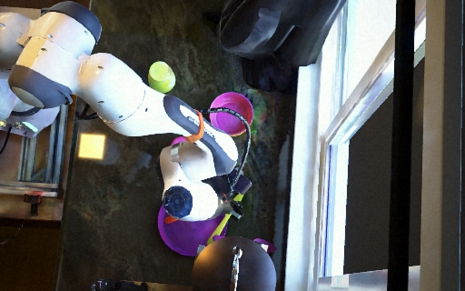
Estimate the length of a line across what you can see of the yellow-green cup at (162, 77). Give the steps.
Physical span ≈ 7.7 cm
Edge pixels: (148, 77), (175, 77)
Apparent span = 175 − 148 = 27 px
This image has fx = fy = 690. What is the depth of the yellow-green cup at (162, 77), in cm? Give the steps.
Depth = focal length × physical span ÷ apparent span = 690 × 7.7 ÷ 27 = 196.8 cm
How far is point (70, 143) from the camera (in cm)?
193.7
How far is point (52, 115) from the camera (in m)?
1.87
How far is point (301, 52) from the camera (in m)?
1.75
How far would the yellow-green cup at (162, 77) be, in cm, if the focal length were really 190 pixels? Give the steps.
Depth = focal length × physical span ÷ apparent span = 190 × 7.7 ÷ 27 = 54.2 cm
